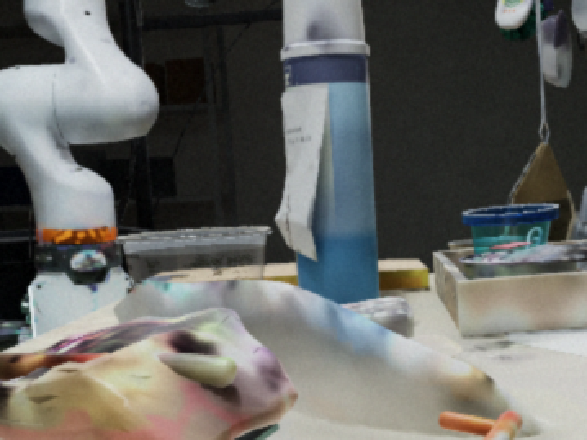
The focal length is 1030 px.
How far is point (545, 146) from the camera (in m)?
1.02
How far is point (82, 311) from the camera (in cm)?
143.5
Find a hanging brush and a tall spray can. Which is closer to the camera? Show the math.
Hanging brush: at (553, 43), depth ≈ 98.7 cm
Tall spray can: at (311, 221), depth ≈ 77.1 cm
Compare the depths: 77.1 < 98.7
Closer: tall spray can
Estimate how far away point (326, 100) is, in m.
0.77
